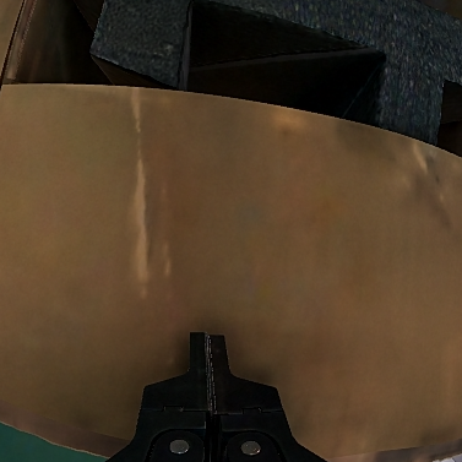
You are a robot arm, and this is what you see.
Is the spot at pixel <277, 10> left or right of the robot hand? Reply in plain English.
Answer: In the photo, the spot at pixel <277, 10> is found to the right of the gripper.
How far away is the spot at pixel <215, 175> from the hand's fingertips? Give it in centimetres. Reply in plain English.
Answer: The Euclidean distance from the gripper fingertips to the spot at pixel <215, 175> is 6.2 cm.
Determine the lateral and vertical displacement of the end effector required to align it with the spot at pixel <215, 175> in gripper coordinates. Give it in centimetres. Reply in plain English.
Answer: The alignment correction needed for the spot at pixel <215, 175> in the gripper frame is 0.4 cm to the right and 5.4 cm up.
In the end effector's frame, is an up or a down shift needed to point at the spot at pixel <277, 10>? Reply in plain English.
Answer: In the gripper's frame, pointing straight at the spot at pixel <277, 10> requires the gripper to move up.
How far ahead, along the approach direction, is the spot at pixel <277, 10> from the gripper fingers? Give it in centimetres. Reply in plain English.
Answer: The gripper's remaining advance to be level with the spot at pixel <277, 10> is 6.5 cm.
